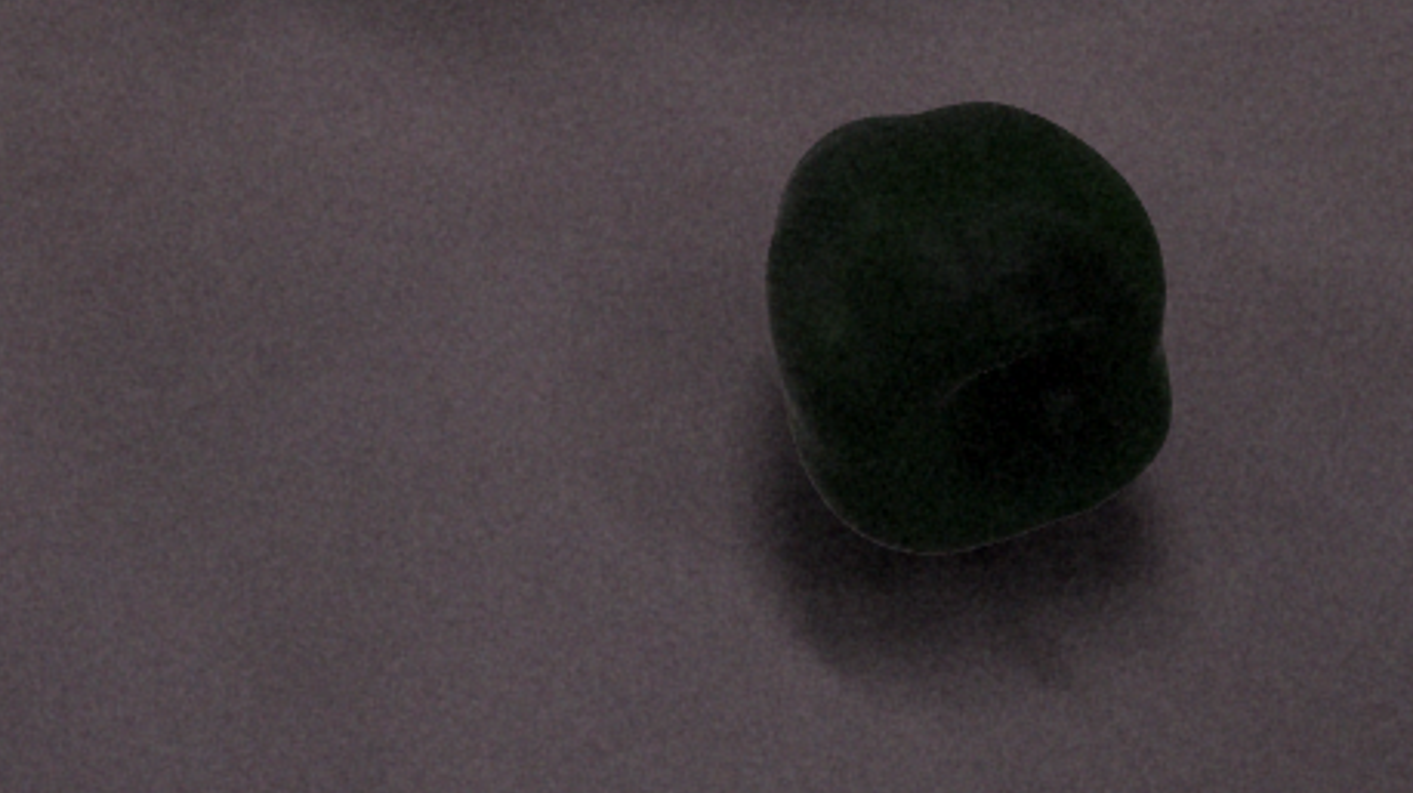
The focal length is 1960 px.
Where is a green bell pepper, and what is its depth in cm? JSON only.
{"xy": [1019, 384], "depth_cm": 31.6}
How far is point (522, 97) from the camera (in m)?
0.497
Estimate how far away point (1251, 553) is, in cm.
33.5
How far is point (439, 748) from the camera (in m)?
0.294
